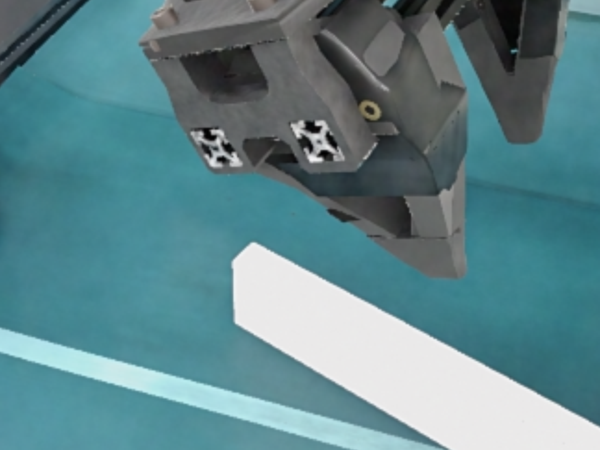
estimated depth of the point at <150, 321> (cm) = 39.3
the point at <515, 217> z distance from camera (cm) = 45.2
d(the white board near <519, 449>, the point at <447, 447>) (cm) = 3.8
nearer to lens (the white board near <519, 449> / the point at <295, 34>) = point at <295, 34>
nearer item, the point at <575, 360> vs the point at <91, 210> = point at <575, 360>
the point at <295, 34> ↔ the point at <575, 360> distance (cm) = 28.4
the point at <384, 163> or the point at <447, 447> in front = point at <384, 163>
